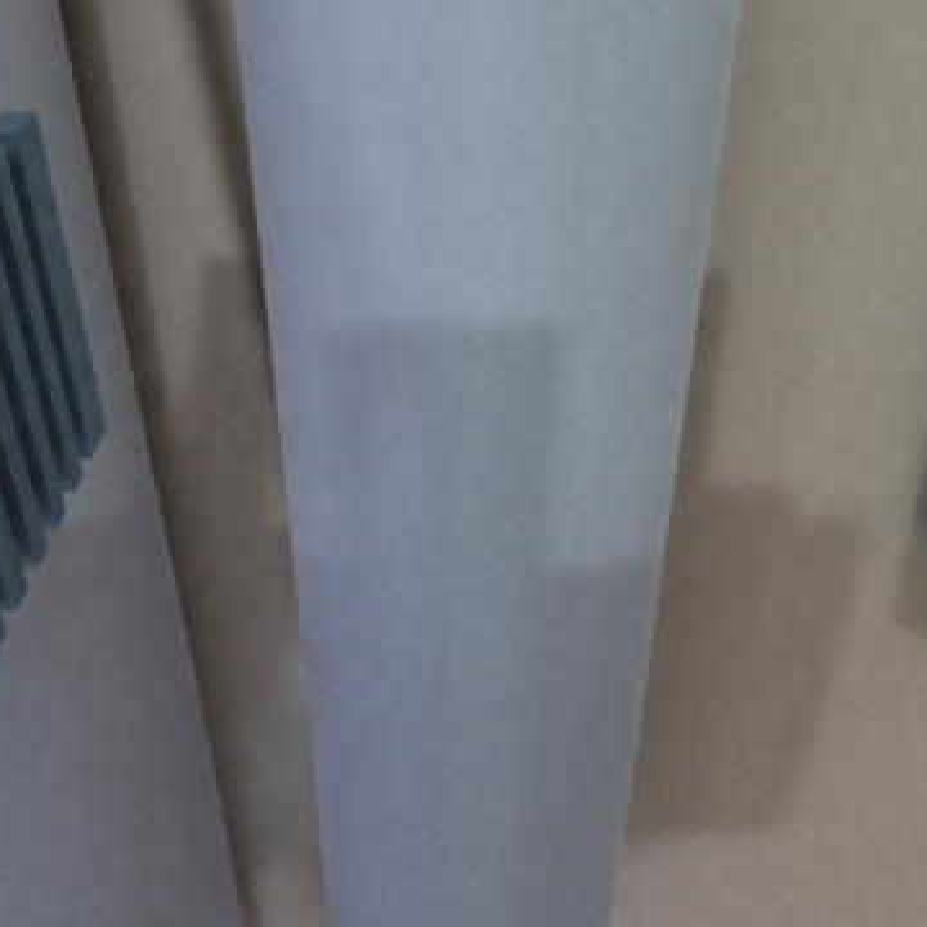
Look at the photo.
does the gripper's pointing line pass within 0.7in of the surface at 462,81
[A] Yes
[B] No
[A]
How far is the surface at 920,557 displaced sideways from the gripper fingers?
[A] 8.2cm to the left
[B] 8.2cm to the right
[B]
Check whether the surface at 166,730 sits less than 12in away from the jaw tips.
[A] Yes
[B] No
[A]
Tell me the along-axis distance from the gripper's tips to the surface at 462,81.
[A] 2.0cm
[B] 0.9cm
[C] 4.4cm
[C]
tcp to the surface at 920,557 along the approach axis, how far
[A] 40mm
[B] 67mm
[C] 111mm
[C]
